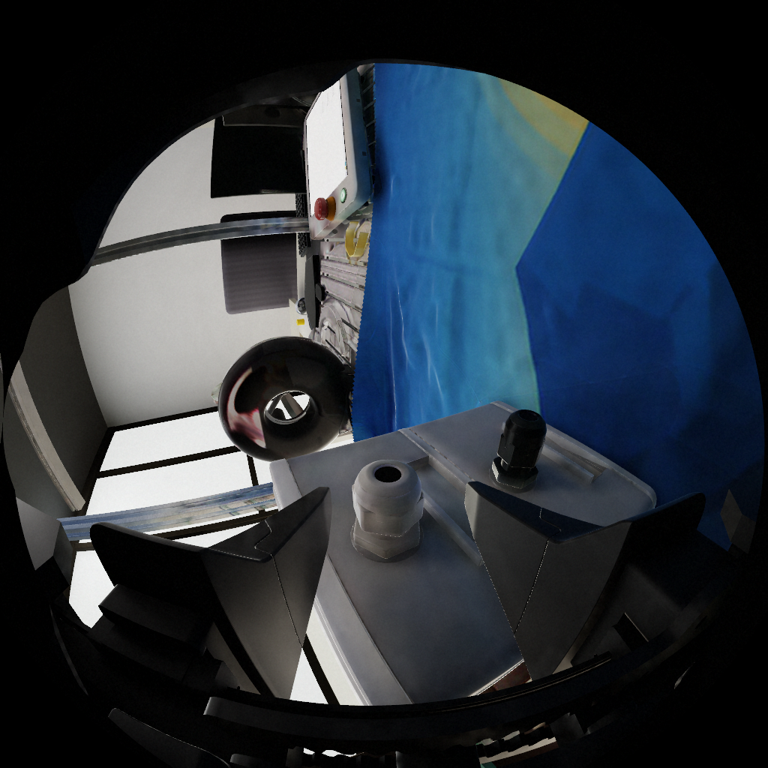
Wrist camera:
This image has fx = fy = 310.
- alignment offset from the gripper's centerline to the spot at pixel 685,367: 6 in right; 2 in up
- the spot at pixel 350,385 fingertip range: 17 in
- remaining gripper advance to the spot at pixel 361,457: 3 in
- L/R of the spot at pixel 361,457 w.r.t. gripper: Left
